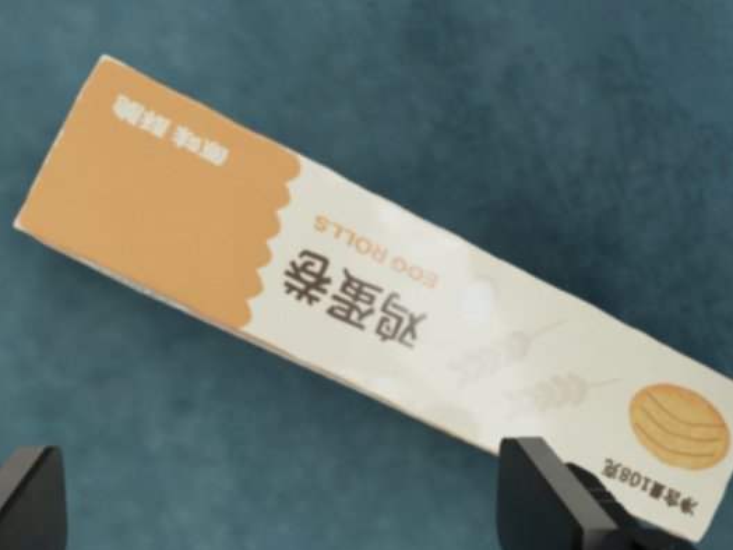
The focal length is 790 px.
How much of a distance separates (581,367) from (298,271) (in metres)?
0.092

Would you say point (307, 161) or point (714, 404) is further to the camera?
point (714, 404)

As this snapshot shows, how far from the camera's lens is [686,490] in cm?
25.4

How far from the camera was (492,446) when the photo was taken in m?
0.235

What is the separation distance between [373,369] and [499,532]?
0.080m

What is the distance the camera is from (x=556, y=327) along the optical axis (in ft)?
0.794

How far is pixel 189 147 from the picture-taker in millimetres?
211

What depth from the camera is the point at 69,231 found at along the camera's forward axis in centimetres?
20.1

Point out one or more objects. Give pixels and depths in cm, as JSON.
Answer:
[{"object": "orange box", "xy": [279, 265], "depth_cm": 21.8}]

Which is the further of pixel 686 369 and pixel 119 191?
pixel 686 369

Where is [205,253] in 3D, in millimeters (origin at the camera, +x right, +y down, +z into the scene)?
(-43, -6, 212)

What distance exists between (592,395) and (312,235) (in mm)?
99

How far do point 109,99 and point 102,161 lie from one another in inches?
0.65

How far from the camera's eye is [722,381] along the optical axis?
0.259 metres

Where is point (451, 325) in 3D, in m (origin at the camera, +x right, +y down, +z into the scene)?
(0.025, 0.015, 0.232)

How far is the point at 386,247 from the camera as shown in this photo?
227 millimetres

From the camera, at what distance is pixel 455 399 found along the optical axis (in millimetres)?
232
